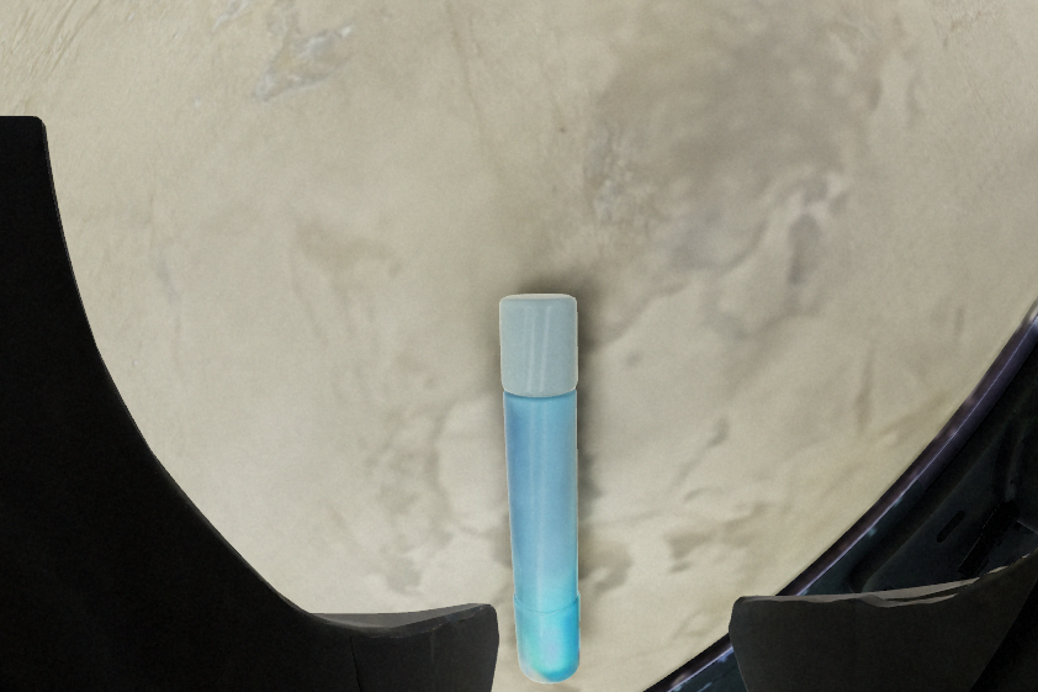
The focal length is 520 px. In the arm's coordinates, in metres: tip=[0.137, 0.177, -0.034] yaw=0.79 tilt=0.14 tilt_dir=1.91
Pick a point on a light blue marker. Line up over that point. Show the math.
Light blue marker: at (550, 447)
Going straight down, the gripper lands at: (594, 484)
Error right in the image ≈ -0.014 m
Error up in the image ≈ 0.021 m
Image right, in the arm's axes = (cos(yaw), sin(yaw)) = (cos(0.79), sin(0.79)) = (0.704, 0.710)
Image up, in the arm's axes = (-sin(yaw), cos(yaw)) = (-0.710, 0.704)
Move = error right * image right + error up * image up = -0.014 * (0.704, 0.710) + 0.021 * (-0.710, 0.704) = (-0.025, 0.005) m
Goal = tip + move = (0.137, 0.177) + (-0.025, 0.005) = (0.112, 0.182) m
Distance to move = sqrt((-0.025)^2 + 0.005^2) = 0.025 m
Already lined up (within 0.02 m)? 0.025 >= 0.02, so no
